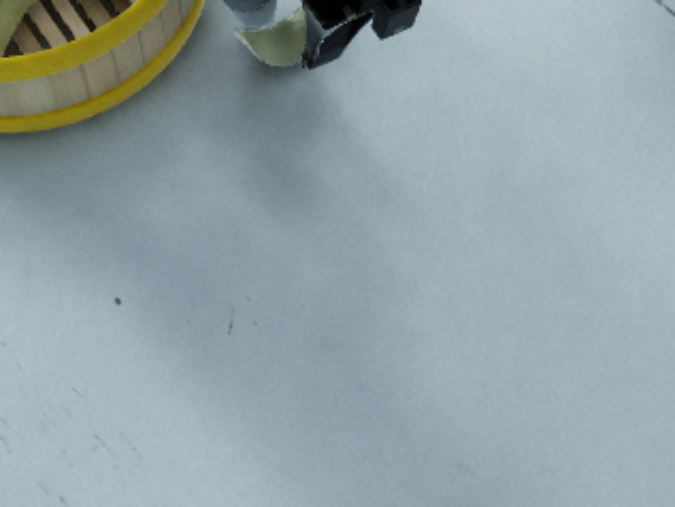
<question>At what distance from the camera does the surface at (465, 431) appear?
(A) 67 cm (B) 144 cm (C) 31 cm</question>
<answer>A</answer>
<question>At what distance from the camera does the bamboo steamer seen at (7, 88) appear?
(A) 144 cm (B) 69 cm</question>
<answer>B</answer>
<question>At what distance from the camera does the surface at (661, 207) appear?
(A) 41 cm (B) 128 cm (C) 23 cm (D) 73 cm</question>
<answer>D</answer>
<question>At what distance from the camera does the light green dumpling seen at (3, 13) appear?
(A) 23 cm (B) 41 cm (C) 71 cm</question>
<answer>C</answer>
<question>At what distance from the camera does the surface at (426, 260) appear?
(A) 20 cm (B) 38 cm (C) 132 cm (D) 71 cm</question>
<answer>D</answer>
